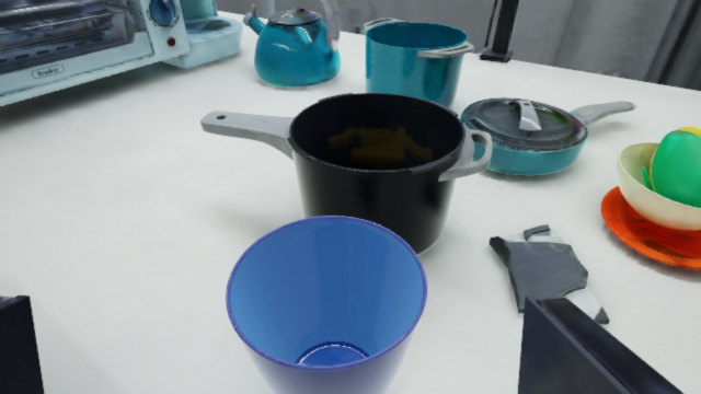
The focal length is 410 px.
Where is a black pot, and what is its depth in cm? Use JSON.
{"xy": [370, 142], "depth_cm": 33.4}
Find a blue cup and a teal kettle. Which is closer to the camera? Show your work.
Blue cup: pixel (342, 277), depth ≈ 20.7 cm
Teal kettle: pixel (296, 47), depth ≈ 51.7 cm
Compare the depths: 20.7 < 51.7
Closer: blue cup
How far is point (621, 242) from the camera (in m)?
0.293
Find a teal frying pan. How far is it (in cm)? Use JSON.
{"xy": [501, 157], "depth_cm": 35.2}
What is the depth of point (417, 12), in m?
1.154
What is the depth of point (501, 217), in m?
0.317
